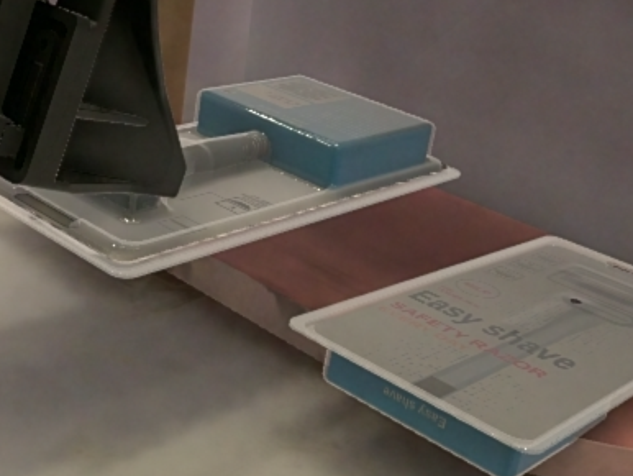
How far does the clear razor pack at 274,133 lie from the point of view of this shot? Estimated at 16.6 in.
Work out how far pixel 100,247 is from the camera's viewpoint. Maybe 13.2 in.
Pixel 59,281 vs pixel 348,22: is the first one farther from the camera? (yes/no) no
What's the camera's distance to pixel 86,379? It's 16.3 in away.
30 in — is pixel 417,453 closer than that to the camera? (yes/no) yes
